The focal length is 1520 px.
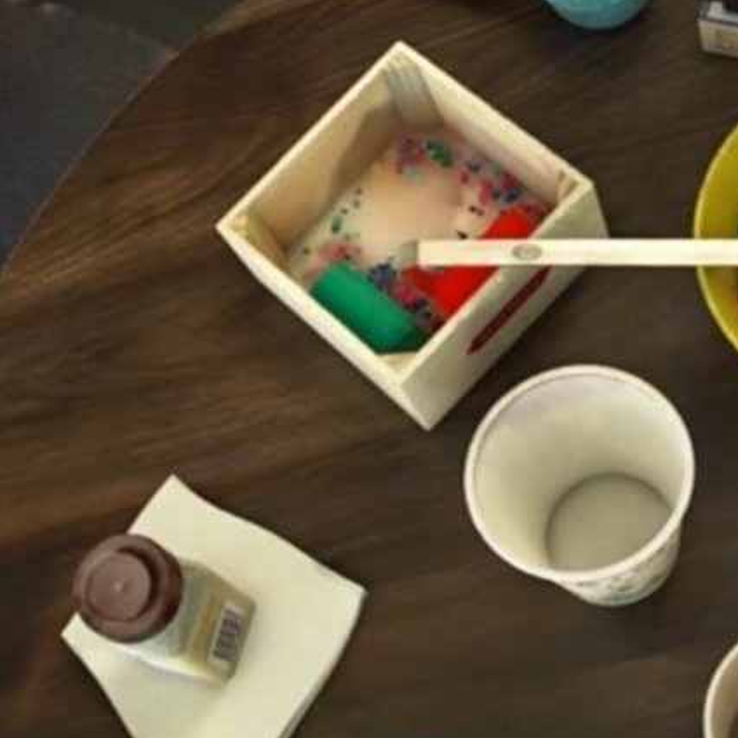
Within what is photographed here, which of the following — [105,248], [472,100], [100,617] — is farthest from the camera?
[105,248]

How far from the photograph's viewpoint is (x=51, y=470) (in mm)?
791

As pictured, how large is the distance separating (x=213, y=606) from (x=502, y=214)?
245 mm

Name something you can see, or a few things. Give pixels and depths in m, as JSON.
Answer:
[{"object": "patterned paper cup", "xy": [552, 462], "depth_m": 0.676}, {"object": "napkins", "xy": [291, 641], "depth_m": 0.713}, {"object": "wooden box", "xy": [305, 207], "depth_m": 0.782}]

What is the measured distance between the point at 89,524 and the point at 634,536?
10.83 inches

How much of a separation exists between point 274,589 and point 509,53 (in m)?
0.310

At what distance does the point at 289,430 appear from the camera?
76.2cm

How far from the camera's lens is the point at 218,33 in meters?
0.865

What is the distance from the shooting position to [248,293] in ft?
2.616

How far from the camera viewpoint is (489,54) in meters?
0.811

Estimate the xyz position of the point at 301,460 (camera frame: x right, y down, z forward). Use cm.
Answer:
(-3.3, 4.5, 75.4)

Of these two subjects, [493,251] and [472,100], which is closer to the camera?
[493,251]

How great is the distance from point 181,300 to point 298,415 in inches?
3.84

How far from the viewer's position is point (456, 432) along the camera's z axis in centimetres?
73.7

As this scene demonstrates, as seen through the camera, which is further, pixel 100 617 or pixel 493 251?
pixel 493 251

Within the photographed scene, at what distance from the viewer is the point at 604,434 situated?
663mm

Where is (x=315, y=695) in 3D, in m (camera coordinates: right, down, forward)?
(-0.025, 0.151, 0.709)

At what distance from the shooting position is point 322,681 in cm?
70.9
